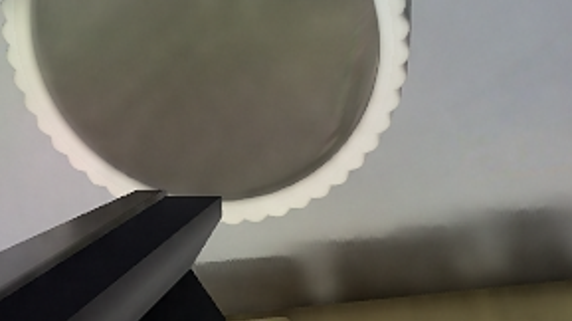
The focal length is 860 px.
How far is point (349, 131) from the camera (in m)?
0.168
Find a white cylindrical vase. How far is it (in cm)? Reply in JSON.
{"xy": [274, 48], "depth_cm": 27.1}
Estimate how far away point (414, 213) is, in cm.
39.6
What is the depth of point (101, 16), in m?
0.196
